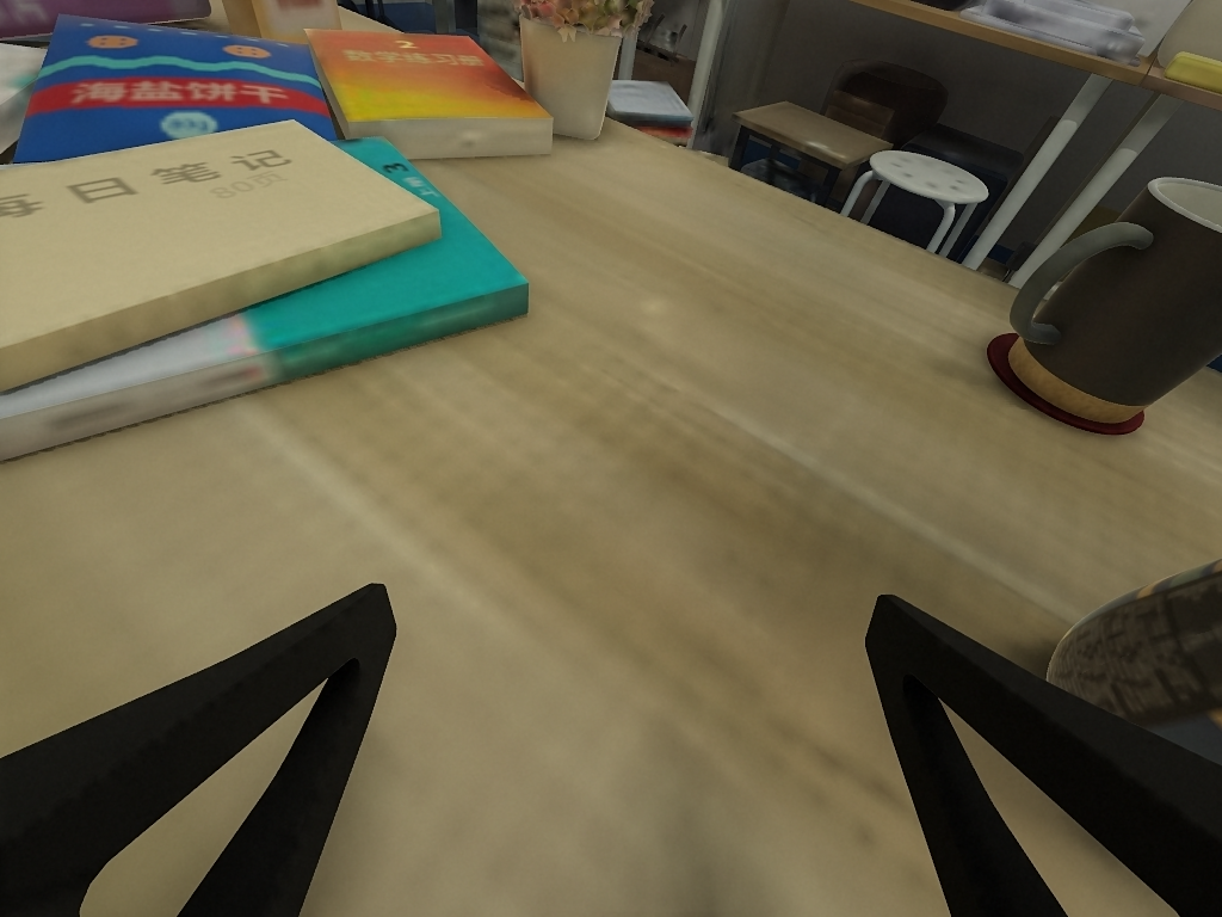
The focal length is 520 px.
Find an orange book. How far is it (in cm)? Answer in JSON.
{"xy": [485, 116], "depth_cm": 39.7}
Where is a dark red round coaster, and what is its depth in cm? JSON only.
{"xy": [1000, 357], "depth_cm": 32.8}
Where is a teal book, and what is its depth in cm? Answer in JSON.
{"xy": [50, 416], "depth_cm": 18.7}
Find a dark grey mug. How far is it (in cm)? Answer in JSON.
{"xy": [1091, 351], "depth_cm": 27.6}
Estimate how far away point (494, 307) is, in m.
0.273
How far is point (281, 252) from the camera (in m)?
0.233
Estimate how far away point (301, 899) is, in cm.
8.4
